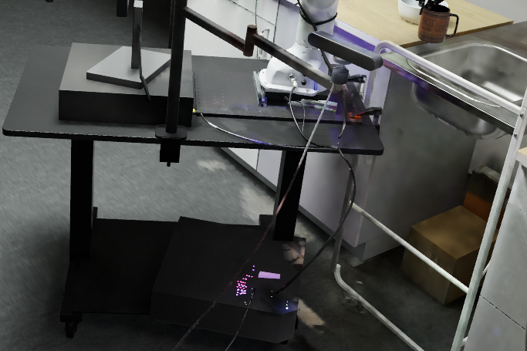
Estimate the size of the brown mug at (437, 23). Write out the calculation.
True span ≈ 12.6 cm
Opposite edges: (419, 21), (457, 27)
Span in the image = sqrt((457 - 419)^2 + (27 - 21)^2) = 38 px
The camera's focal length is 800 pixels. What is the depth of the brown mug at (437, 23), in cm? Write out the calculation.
Depth = focal length * true span / span in the image = 800 * 12.6 / 38 = 265.3 cm
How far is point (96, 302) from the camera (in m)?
2.566
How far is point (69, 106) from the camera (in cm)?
227.4
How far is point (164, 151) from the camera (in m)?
2.269
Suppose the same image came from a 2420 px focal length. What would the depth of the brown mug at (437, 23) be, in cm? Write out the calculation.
Depth = focal length * true span / span in the image = 2420 * 12.6 / 38 = 802.4 cm
